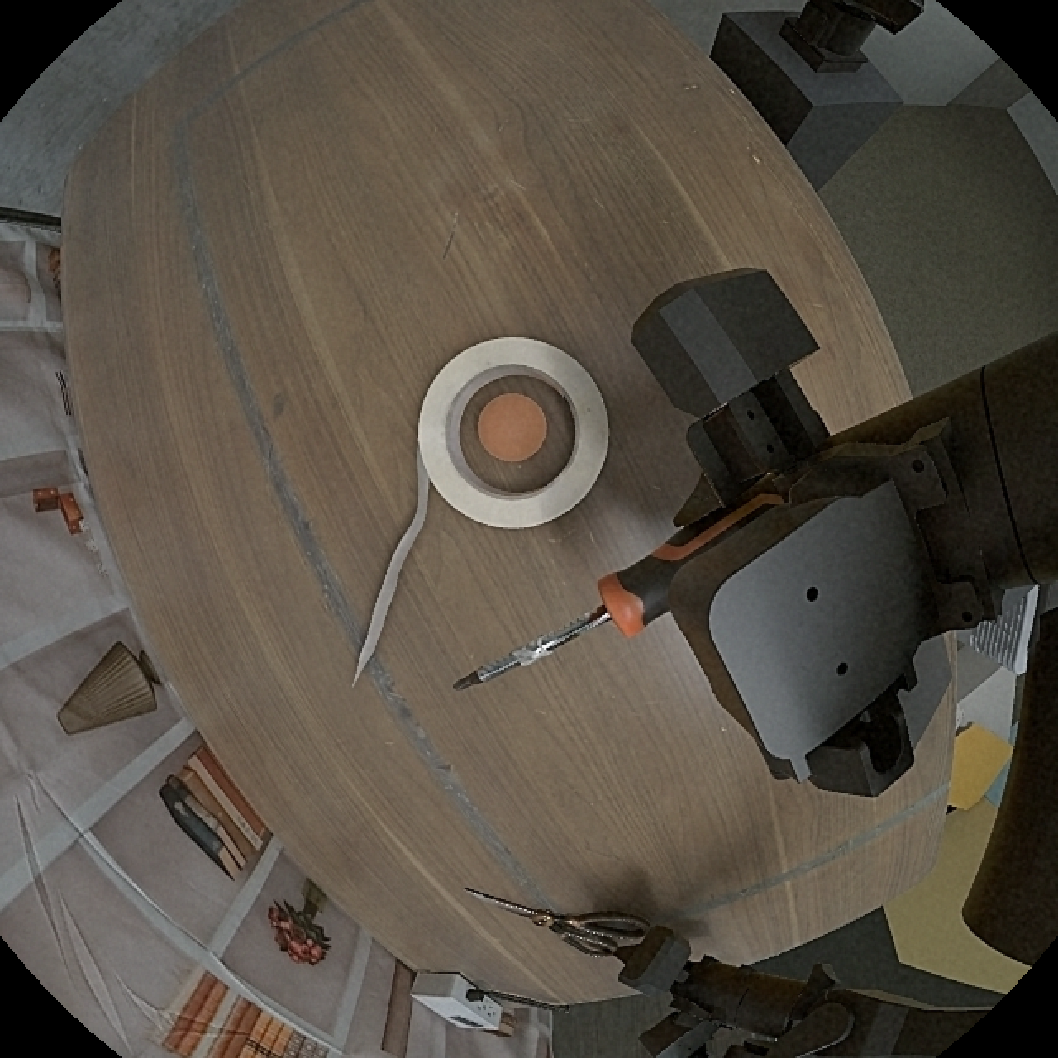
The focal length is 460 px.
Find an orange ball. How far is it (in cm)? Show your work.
Location: (503, 430)
Endpoints: (488, 403), (536, 451)
Size in the image = √((536 − 488)² + (451 − 403)²) = 68 px
Actual size ≈ 3.9 cm
Distance from the camera = focal length × actual size / size in the image = 460 × 3.9 / 68 = 26.4 cm
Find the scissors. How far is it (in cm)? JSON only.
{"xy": [564, 933], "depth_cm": 35.9}
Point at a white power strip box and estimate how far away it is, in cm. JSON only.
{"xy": [442, 999], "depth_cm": 37.2}
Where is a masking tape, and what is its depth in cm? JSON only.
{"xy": [513, 508], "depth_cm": 27.6}
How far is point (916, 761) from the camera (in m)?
0.302
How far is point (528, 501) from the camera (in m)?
0.274
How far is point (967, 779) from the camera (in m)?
0.930
